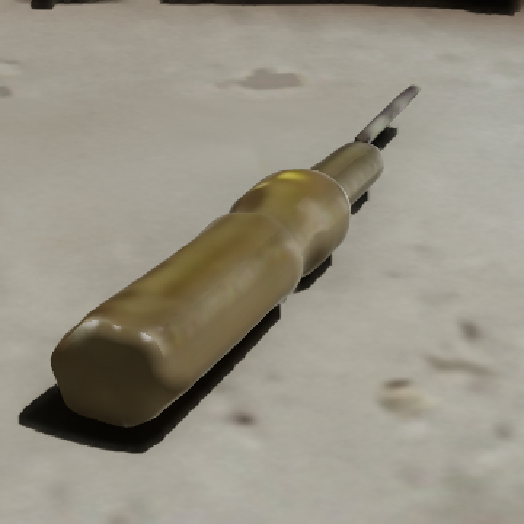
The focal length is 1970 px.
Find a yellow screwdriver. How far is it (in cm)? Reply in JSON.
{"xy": [159, 318], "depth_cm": 29.0}
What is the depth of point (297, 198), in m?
0.333
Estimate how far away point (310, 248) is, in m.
0.332
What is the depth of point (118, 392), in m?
0.291
